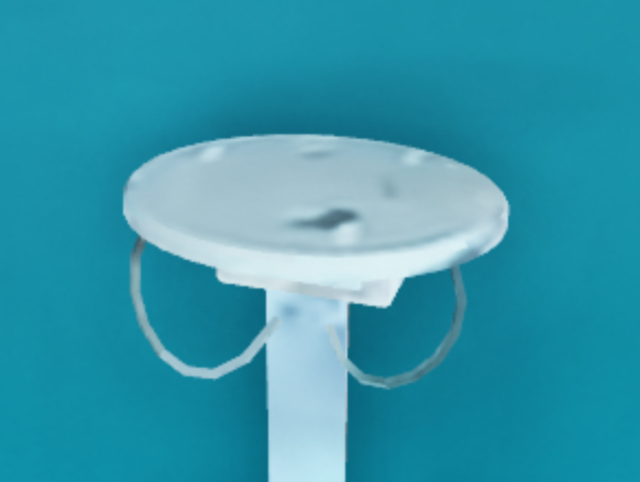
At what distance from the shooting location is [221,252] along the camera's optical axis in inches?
3.83

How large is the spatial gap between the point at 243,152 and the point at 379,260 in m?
0.04

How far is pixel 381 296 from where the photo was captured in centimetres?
11.2

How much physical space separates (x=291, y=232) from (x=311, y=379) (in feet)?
0.09

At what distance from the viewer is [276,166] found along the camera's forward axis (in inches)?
4.77

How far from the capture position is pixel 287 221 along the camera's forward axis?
10.4 cm

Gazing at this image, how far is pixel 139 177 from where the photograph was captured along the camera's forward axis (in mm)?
115

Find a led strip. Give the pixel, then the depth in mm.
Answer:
(247, 227), 102 mm

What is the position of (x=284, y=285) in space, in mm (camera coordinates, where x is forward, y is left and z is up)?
(115, 4, -5)

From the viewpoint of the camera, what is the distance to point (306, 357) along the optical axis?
12.2cm

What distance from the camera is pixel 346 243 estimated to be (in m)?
0.10

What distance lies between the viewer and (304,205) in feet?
0.36

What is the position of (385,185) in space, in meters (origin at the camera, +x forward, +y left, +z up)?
(0.116, -0.007, 0.006)

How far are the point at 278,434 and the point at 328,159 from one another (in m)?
0.03
